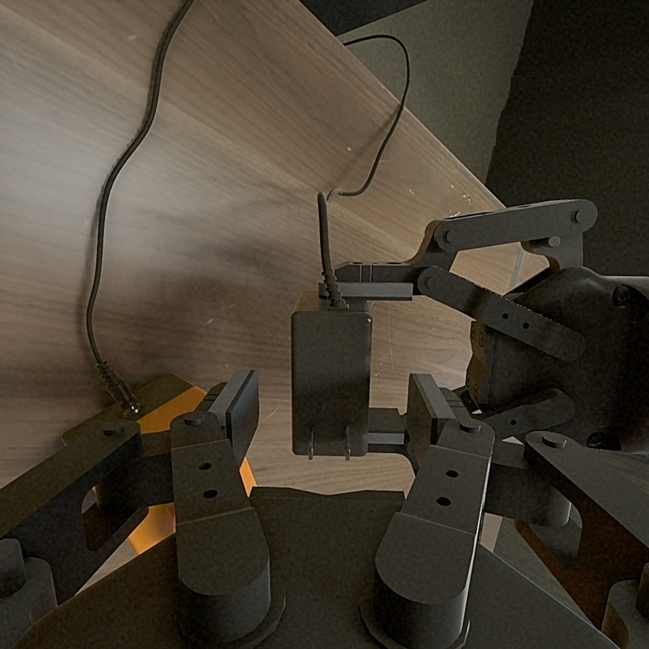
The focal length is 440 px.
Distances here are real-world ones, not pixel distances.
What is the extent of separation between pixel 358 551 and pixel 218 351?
24.4 centimetres

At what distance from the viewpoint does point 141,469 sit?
0.347ft

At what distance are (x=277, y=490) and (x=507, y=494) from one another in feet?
0.185

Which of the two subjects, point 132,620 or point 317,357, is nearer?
point 132,620

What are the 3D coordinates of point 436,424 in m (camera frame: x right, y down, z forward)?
(0.031, 0.027, 0.118)

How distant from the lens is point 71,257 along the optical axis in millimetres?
229

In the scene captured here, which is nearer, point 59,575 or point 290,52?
point 59,575

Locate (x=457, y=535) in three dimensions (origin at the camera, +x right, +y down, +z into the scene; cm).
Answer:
(1.9, 3.1, 6.4)

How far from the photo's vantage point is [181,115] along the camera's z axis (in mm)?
255

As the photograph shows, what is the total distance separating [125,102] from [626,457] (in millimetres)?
1968

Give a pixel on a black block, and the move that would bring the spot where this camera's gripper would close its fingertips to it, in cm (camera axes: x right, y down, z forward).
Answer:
(344, 407), offset (0.4, 0.4, 0.6)

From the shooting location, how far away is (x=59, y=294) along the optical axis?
22.9cm

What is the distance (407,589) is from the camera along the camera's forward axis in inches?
2.14

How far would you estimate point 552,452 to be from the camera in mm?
100

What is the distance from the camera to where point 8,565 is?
6.9cm

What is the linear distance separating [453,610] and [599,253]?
2061 mm

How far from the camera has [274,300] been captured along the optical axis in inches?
12.88

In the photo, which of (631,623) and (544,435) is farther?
(544,435)
